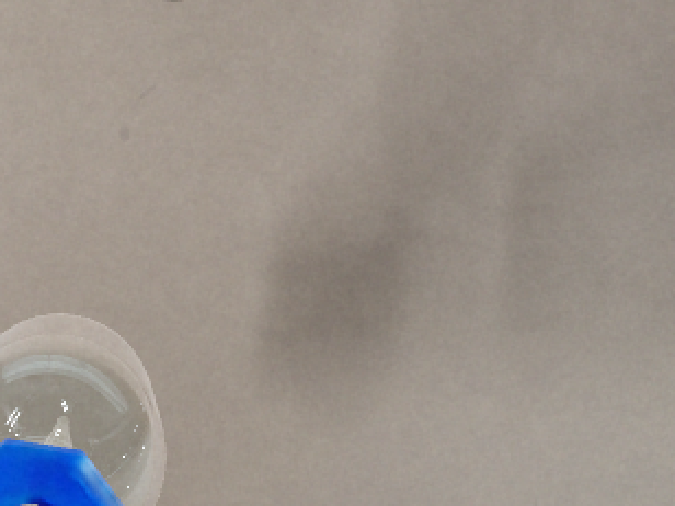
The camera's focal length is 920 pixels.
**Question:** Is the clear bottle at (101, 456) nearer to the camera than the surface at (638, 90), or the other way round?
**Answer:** the clear bottle at (101, 456)

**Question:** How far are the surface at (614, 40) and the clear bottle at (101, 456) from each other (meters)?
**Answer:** 0.194 meters

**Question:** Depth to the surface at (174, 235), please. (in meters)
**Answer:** 0.271 meters

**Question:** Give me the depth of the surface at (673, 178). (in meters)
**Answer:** 0.305 meters

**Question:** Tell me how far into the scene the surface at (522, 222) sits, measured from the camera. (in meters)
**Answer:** 0.295 meters

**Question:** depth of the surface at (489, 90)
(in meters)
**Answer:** 0.289 meters

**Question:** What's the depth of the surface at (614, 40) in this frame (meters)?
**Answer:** 0.296 meters

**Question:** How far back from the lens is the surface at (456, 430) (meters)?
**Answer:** 0.297 meters

